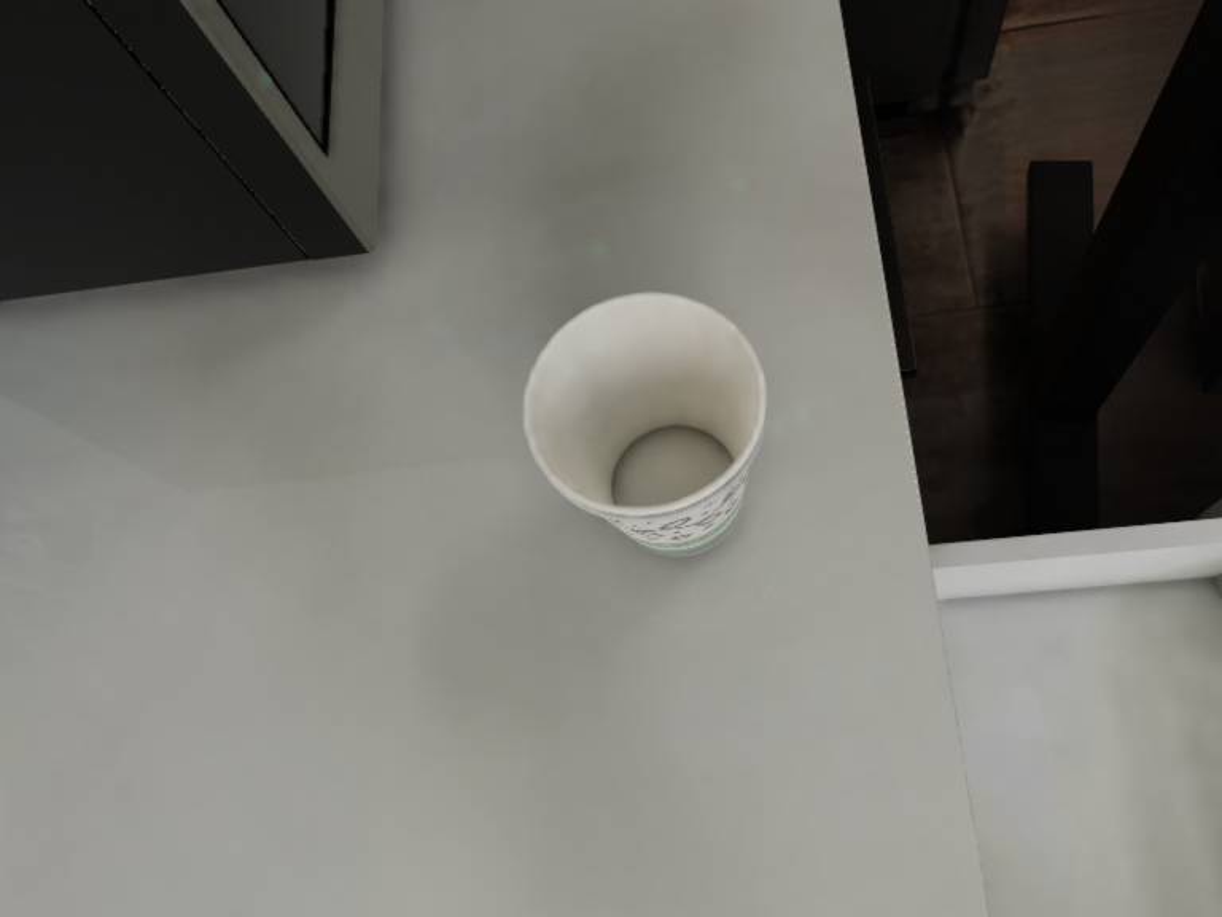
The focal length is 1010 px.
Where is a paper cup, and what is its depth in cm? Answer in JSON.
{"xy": [675, 371], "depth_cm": 43.1}
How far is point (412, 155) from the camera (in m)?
0.579
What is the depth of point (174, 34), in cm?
38.1
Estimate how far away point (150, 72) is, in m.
0.400
